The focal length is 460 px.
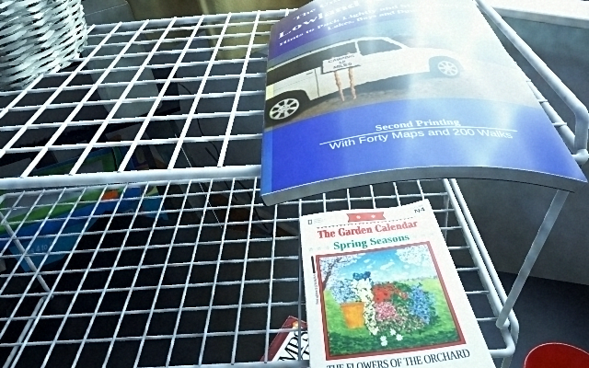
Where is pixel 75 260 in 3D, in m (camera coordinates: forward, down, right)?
(0.746, 0.125, -0.358)

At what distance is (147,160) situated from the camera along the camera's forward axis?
4.079ft

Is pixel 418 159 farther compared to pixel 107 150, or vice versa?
pixel 107 150

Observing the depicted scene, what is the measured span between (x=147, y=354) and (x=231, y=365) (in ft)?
0.917

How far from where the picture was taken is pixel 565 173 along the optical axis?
211mm

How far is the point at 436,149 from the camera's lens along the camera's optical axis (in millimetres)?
210

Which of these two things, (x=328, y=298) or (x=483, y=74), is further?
(x=328, y=298)

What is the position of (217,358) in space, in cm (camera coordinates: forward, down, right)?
(58.3, 22.2, -9.8)

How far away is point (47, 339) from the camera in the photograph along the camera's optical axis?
2.076 ft

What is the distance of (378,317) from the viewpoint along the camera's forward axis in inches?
14.72

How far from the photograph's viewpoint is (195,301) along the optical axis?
657mm

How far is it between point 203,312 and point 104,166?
0.540m

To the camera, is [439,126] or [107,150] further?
[107,150]

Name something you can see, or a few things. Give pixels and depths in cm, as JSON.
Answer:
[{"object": "white wire shelf", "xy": [165, 174], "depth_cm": 24.3}]

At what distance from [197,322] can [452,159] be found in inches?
20.12

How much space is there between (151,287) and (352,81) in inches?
11.52

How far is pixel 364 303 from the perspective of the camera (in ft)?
1.268

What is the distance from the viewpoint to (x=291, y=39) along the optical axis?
13.04 inches
